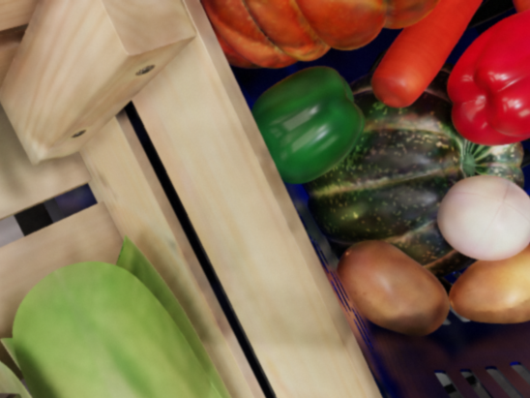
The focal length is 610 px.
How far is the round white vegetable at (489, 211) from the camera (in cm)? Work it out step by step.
Physical span ≈ 5.7 cm
Opposite edges: (474, 258), (501, 178)
Span in the image = √((501 - 474)² + (258 - 178)²) = 84 px
Depth = focal length × physical span / span in the image = 610 × 5.7 / 84 = 41.4 cm
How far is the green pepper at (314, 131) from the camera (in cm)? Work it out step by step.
Physical span ≈ 7.1 cm
Opposite edges: (287, 76), (333, 168)
Span in the image = √((333 - 287)² + (168 - 76)²) = 103 px
Depth = focal length × physical span / span in the image = 610 × 7.1 / 103 = 42.0 cm
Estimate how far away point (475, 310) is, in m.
0.427
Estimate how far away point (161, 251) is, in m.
0.296
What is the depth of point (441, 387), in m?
0.377
